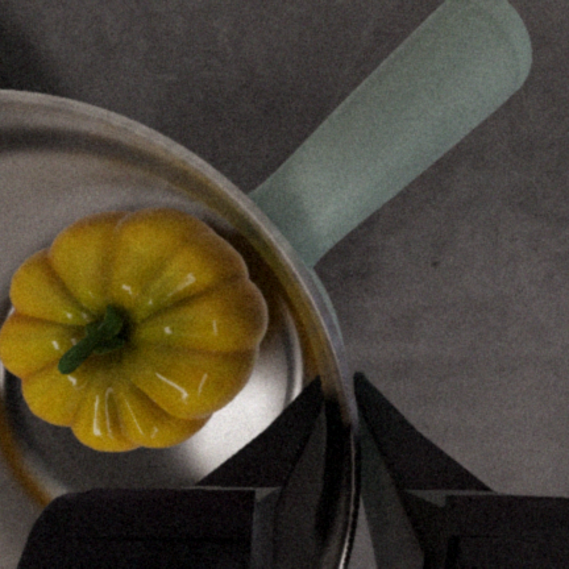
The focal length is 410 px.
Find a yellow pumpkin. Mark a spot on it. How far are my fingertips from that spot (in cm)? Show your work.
Where the fingertips would meet: at (338, 393), depth ~ 13.0 cm
Yellow pumpkin: at (116, 322), depth ~ 11.8 cm
Forward = object depth - fingertip depth = 11.8 - 13.0 = -1.2 cm
Right of the fingertips ~ -6.3 cm
Down from the fingertips ~ -2.3 cm
Total distance = sqrt(forward**2 + right**2 + down**2) = sqrt((-1.2)**2 + (-6.3)**2 + (-2.3)**2) = 6.8 cm
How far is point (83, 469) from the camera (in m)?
0.17
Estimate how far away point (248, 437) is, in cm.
17.4
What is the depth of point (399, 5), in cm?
29.8
